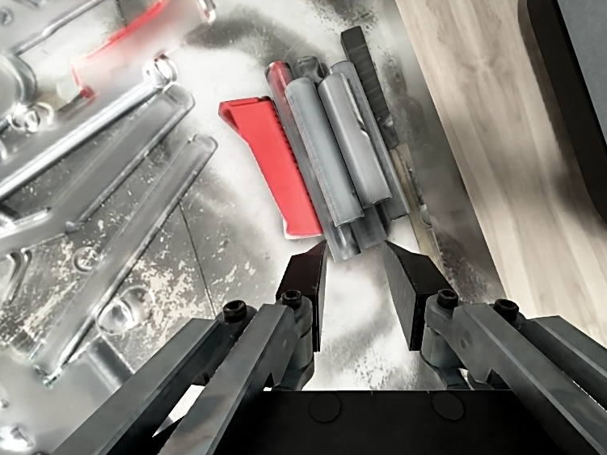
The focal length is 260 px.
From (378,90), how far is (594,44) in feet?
1.212

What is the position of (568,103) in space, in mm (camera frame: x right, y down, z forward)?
(415, -194, 335)

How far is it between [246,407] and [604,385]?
2.11 inches

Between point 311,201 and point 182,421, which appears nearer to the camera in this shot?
point 182,421

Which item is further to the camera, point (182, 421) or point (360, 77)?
point (360, 77)

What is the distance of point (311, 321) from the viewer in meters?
0.067

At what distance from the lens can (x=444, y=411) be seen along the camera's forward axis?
36 mm

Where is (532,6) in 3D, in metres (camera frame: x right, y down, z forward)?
(0.372, -0.356, 0.358)

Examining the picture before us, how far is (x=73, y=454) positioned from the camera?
0.033 m

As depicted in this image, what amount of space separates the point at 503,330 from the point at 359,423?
0.031m

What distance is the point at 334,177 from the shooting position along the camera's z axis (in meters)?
0.172

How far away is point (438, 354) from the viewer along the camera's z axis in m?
0.061

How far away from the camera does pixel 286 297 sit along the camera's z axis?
6.5cm

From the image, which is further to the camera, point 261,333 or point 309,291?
point 309,291

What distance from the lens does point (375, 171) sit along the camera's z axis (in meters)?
0.167

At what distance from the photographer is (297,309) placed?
0.214ft

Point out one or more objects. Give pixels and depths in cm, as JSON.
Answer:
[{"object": "red angular handle", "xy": [298, 216], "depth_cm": 19.5}, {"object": "short gray pipe", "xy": [376, 181], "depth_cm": 16.6}]
